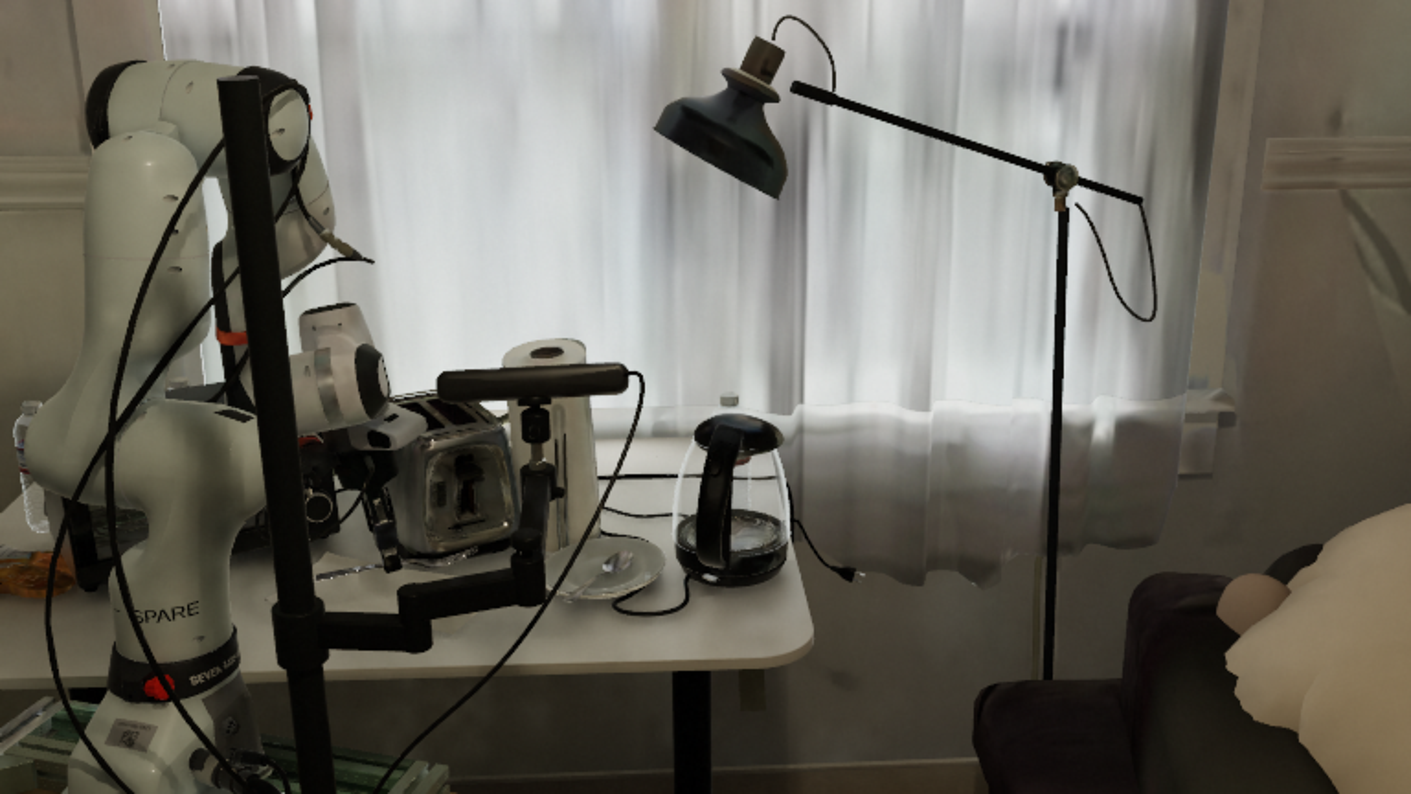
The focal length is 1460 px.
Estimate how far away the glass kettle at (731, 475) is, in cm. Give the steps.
Real size ~ 21.7 cm
Opposite edges: (731, 414), (731, 576)
Size in the image = 576 - 414 = 162 px
Distance = focal length * real size / size in the image = 1460 * 21.7 / 162 = 195.6 cm
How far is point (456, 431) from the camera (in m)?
2.044
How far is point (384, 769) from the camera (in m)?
1.516
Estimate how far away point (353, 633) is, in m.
1.198
